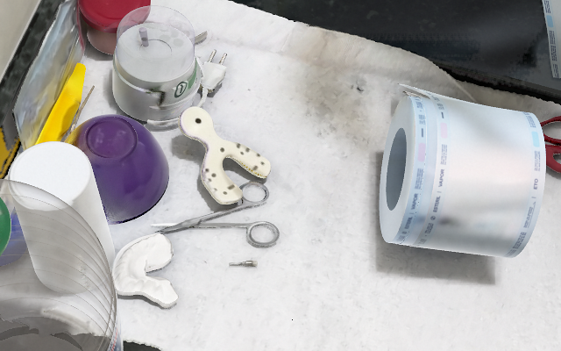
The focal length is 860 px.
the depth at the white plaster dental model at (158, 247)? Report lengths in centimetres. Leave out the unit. 78
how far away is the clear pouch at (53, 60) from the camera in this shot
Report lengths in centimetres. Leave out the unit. 83
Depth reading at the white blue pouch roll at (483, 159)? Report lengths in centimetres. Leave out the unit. 72
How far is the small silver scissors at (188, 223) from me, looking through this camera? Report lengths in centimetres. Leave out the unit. 81
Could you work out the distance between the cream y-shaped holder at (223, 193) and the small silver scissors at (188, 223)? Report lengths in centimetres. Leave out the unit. 4
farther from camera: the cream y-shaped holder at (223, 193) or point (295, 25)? point (295, 25)
